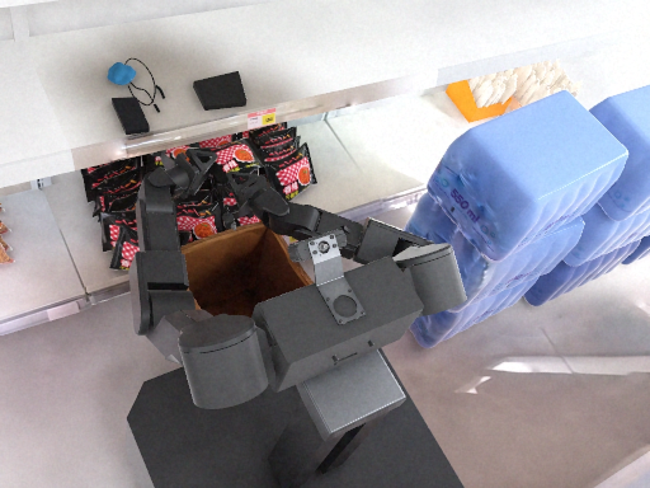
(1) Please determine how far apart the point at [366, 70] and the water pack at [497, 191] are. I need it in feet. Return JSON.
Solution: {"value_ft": 1.4}
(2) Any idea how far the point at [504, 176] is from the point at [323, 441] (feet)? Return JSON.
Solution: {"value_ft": 2.3}
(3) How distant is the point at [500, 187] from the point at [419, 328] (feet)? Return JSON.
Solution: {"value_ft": 1.9}
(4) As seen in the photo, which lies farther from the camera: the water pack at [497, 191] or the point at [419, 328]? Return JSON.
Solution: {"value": "point at [419, 328]"}
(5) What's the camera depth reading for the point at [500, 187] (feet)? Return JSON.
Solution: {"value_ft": 5.0}
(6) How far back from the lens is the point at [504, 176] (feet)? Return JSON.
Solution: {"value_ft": 5.0}
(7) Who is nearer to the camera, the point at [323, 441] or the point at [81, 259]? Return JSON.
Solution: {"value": "point at [323, 441]"}
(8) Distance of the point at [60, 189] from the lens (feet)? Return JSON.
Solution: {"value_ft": 6.1}
